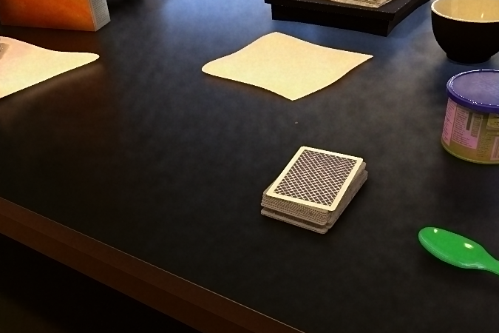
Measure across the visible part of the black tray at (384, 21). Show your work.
Physical size ≈ 25.3 cm
Edges: (272, 14), (422, 4)
Size in the image = √((422 − 272)² + (14 − 4)²) = 150 px
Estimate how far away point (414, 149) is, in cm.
56.6
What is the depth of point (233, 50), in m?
0.812
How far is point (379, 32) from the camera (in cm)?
82.5
